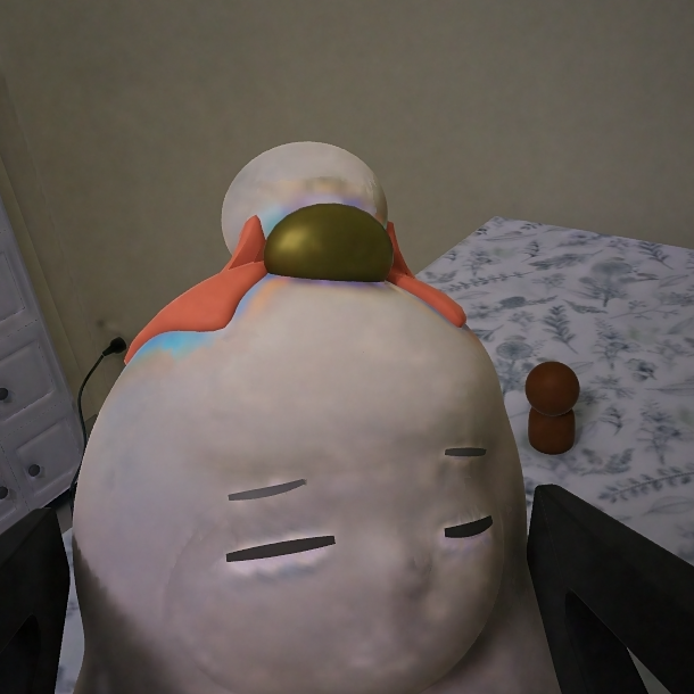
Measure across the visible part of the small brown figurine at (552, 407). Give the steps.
Physical size: about 6.9 cm
Opposite edges: (552, 360), (552, 454)
Size in the image = 454 - 360 = 94 px
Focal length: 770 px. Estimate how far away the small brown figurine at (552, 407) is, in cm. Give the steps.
Depth = focal length * physical size / size in the image = 770 * 6.9 / 94 = 56.5 cm
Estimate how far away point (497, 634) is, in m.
0.105
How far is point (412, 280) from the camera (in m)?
0.106
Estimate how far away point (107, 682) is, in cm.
10.5
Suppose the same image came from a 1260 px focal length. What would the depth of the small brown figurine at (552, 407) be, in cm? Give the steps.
Depth = focal length * physical size / size in the image = 1260 * 6.9 / 94 = 92.5 cm
